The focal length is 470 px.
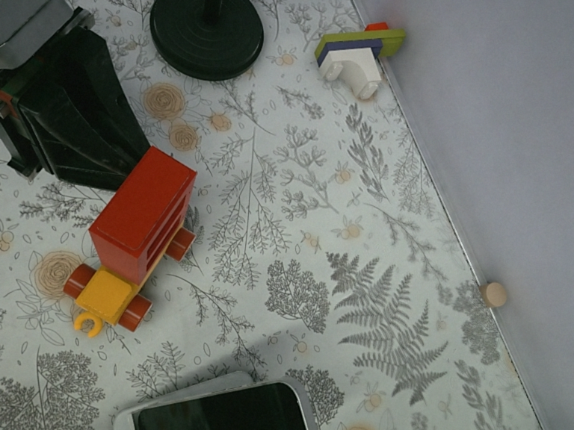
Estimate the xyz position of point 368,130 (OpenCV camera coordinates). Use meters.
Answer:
(0.086, -0.090, 0.502)

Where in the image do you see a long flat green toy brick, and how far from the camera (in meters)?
[392, 45], 0.514 meters

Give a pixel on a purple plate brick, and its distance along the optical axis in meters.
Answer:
(330,46), 0.481 meters

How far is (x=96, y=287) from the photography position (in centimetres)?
34.2

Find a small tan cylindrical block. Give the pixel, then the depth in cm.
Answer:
(494,298), 47.7 cm

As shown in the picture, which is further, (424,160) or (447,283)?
(424,160)

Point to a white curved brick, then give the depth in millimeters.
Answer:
(341, 66), 482 millimeters

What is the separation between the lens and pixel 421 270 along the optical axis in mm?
471

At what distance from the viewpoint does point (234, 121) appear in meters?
0.465

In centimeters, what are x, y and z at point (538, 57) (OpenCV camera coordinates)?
(20.2, -12.7, 38.0)

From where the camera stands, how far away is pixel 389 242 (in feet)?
1.544

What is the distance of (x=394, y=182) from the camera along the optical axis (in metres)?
0.492

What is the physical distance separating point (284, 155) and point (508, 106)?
20.8 cm

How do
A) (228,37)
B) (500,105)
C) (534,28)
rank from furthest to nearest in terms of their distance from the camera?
(228,37) > (500,105) > (534,28)

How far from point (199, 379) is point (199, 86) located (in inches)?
10.72

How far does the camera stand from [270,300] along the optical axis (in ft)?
1.389

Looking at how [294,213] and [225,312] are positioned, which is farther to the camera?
[294,213]

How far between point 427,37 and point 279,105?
0.552ft

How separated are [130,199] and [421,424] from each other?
12.89 inches

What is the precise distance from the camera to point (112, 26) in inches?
18.11

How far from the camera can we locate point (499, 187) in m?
0.454
